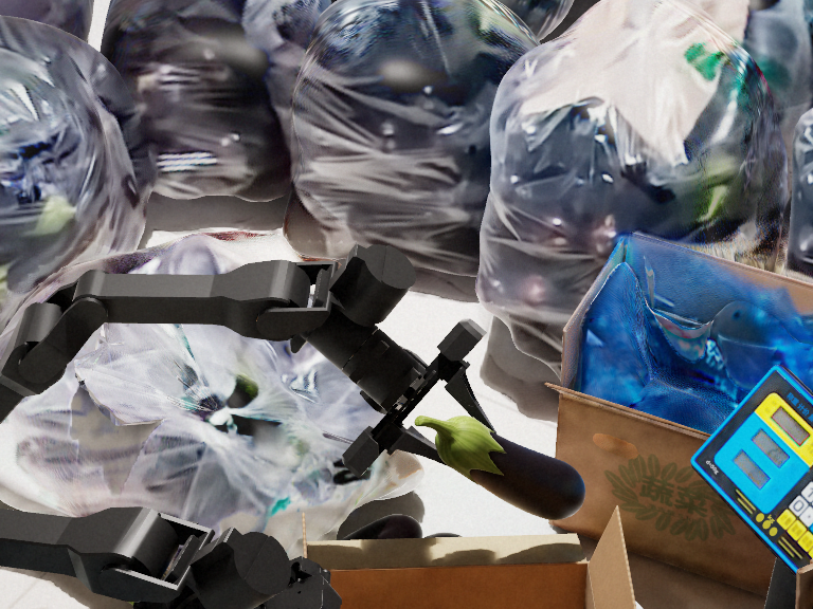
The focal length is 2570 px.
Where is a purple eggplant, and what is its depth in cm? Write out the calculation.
Position in the image: (502, 467)
Edges: (485, 489), (509, 440)
Size in the image = √((509 - 485)² + (489 - 440)²) = 55 px
Real size ≈ 5.4 cm
Depth = focal length × real size / size in the image = 2570 × 5.4 / 55 = 252.3 cm
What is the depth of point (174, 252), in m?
3.135
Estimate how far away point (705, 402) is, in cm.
296.9
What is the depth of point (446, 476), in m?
3.123
